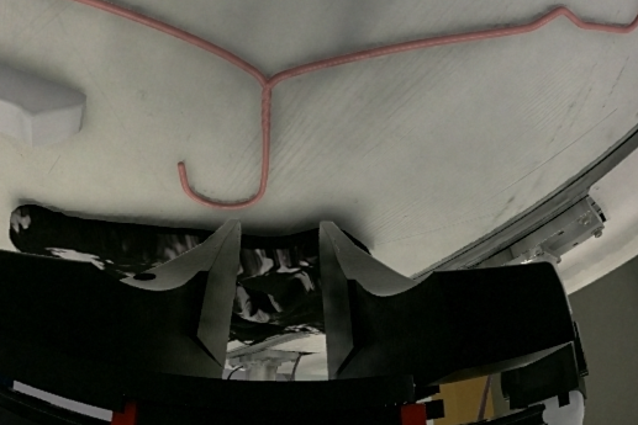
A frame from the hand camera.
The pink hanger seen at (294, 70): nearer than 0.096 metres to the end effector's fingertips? yes
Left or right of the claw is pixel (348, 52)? right
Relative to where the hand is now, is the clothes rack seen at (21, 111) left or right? left
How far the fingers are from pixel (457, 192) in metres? 0.150 metres
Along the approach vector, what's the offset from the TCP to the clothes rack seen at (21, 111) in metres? 0.026 metres
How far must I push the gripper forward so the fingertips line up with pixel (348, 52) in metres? 0.054 metres
